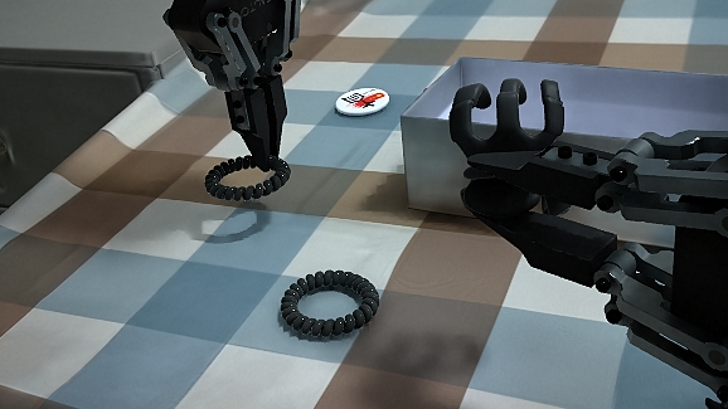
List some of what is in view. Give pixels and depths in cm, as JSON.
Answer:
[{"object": "black coil hair tie", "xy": [247, 195], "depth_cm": 51.7}, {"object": "white pin badge", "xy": [359, 107], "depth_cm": 68.1}]

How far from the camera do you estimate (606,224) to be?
48.7 centimetres

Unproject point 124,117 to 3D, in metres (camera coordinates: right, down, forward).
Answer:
(-0.194, -0.070, 0.691)

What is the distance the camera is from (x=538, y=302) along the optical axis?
1.478 ft

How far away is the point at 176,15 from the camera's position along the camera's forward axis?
1.535ft

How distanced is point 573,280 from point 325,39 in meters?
0.566

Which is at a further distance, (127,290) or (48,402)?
(127,290)

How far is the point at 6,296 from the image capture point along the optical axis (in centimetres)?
51.2

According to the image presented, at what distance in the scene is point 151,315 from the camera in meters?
0.478

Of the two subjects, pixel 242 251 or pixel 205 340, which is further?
pixel 242 251

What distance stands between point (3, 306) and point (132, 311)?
85 millimetres

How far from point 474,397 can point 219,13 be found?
24.1cm

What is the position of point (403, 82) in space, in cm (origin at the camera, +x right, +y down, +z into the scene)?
(3.4, -10.4, 72.9)

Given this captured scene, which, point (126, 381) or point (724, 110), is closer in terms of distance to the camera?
point (126, 381)

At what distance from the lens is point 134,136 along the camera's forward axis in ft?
2.228

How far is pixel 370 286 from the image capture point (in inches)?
18.31

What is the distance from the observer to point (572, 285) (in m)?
0.460

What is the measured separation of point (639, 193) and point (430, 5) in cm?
64.5
